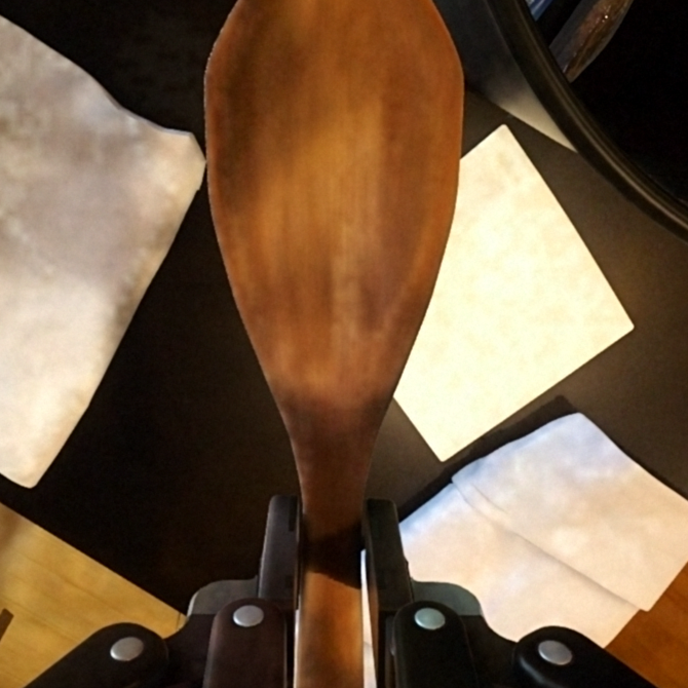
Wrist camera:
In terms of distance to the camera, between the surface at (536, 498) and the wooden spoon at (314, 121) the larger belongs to the surface at (536, 498).
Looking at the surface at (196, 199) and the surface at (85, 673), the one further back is the surface at (196, 199).
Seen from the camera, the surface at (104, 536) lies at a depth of 0.481 m.
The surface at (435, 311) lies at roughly 0.452 m from the camera.
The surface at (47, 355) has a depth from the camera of 0.421 m.
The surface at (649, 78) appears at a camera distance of 0.414 m.
